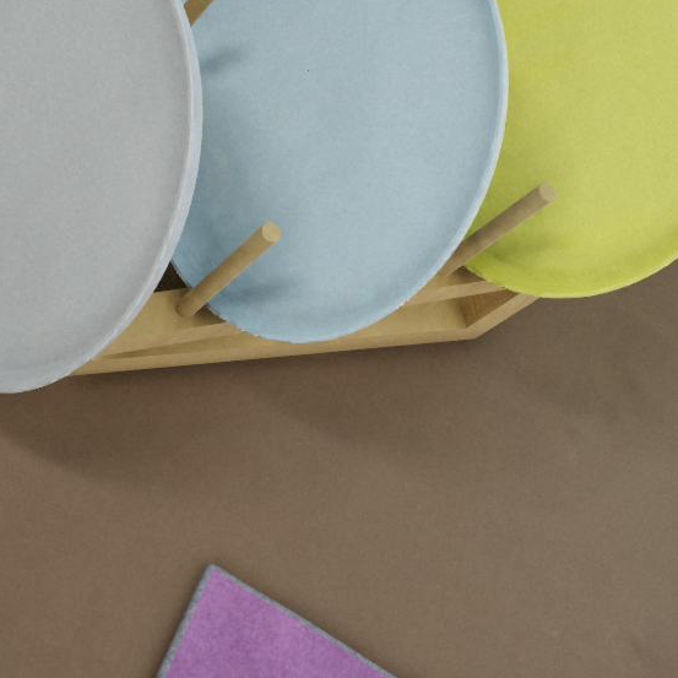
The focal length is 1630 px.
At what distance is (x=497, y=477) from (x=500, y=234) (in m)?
0.15

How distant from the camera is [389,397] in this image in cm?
76.6

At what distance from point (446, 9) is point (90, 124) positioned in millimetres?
141

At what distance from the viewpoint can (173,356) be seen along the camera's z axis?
698mm

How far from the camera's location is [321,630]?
0.70 metres

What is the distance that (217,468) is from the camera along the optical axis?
0.71m

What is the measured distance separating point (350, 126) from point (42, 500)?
0.20 meters

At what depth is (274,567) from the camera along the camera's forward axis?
70.4 centimetres

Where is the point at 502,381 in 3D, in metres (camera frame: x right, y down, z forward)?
(0.079, 0.021, 0.804)

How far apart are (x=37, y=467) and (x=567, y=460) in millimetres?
273

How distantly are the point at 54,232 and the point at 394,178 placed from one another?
0.428ft

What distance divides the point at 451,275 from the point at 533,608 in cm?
16.6

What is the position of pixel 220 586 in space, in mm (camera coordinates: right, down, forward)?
(-49, 102, 684)

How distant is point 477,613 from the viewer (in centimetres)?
74.7

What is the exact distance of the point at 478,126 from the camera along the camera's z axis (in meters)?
0.60

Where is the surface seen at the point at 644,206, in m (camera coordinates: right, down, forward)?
(0.124, -0.054, 0.665)

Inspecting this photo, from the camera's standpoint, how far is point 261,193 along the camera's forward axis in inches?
26.23

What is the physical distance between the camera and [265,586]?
0.70m
